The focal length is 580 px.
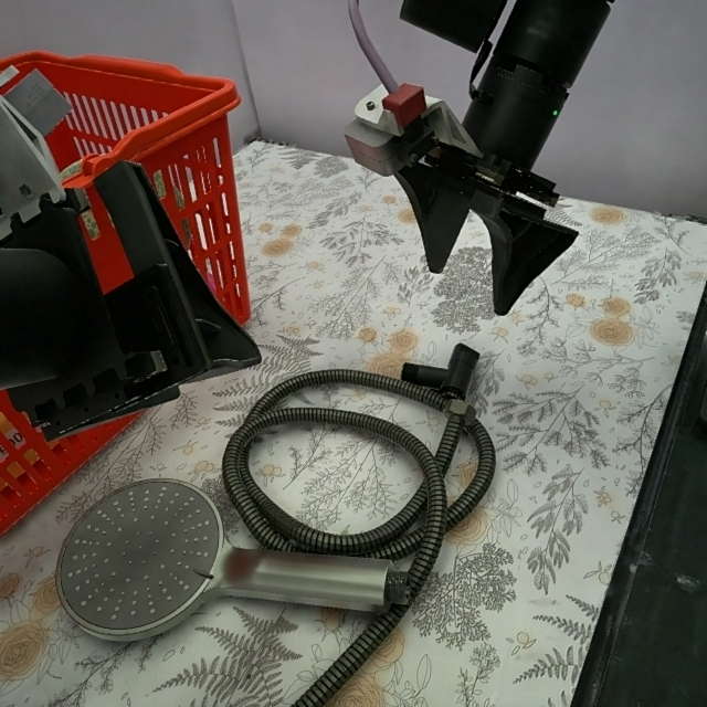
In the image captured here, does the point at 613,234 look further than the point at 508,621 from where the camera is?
Yes

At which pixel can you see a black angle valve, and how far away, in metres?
(446, 379), 0.520 metres

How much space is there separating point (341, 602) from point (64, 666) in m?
0.20

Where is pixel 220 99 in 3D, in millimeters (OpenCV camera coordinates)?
(-106, -201, 462)

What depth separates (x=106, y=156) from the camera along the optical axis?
399 millimetres

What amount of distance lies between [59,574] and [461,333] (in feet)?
1.34

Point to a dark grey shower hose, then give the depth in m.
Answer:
(241, 492), 0.450 m

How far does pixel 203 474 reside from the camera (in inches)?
19.68

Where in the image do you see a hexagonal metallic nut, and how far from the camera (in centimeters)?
(466, 410), 47.4 centimeters

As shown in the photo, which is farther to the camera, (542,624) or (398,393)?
(398,393)

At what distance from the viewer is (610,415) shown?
50.0 centimetres

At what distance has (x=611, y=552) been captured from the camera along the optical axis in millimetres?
414

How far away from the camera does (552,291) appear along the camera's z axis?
2.054 feet

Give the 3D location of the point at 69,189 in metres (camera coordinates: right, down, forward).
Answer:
(-0.121, -0.070, 0.248)

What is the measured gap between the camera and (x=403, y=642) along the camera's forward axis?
38.5 centimetres

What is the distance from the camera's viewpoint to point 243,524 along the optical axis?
0.46 m

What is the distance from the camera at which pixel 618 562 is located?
41.9 centimetres

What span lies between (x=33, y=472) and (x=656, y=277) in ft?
2.06

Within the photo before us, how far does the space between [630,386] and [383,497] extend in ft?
0.81
